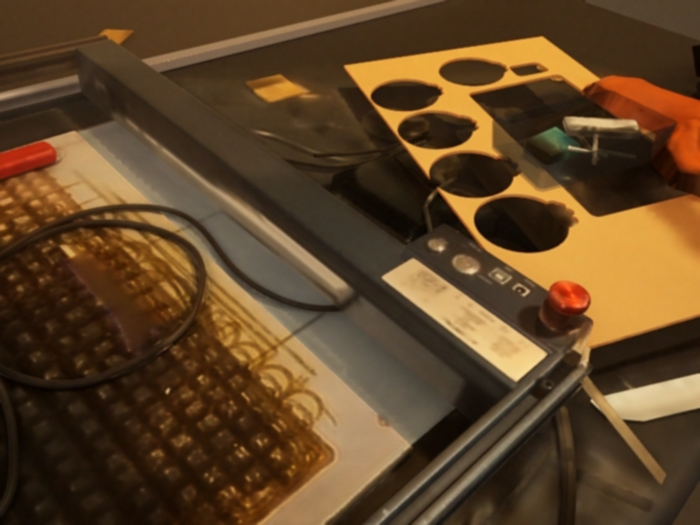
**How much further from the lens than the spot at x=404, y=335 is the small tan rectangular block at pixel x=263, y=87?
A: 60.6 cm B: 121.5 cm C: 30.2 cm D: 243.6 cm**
C

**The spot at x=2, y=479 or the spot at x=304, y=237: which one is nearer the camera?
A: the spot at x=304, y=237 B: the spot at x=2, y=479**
B

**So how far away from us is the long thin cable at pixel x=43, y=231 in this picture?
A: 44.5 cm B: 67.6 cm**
A

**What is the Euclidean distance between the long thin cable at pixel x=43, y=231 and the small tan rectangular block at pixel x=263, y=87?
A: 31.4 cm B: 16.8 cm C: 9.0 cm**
A

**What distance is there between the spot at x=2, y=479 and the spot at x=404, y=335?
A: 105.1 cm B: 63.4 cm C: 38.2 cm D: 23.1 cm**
D

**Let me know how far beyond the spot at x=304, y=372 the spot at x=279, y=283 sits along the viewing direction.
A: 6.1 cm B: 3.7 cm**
A

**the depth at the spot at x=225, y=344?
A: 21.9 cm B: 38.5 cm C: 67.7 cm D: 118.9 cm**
B

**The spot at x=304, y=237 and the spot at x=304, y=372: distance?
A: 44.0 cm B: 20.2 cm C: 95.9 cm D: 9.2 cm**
D

